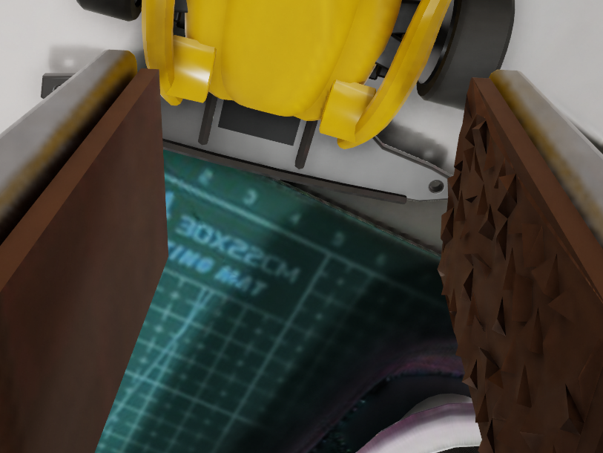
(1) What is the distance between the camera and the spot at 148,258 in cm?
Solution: about 8.0 cm
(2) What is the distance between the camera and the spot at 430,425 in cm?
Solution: about 13.0 cm
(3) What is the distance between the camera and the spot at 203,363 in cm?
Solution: about 16.6 cm
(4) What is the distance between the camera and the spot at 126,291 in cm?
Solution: about 7.0 cm
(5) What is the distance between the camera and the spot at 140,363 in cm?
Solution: about 16.6 cm
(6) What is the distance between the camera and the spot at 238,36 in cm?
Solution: about 11.1 cm
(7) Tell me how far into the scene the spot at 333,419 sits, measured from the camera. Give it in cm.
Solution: about 17.4 cm
